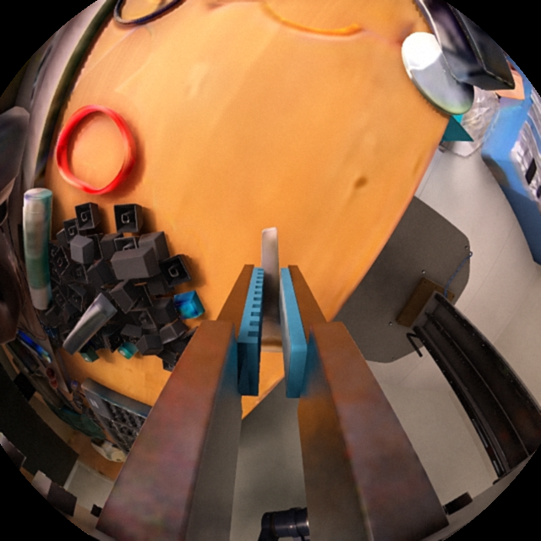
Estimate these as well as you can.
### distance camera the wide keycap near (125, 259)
~112 millimetres

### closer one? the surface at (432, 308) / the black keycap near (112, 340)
the black keycap near (112, 340)

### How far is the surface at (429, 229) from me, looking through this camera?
~491 millimetres

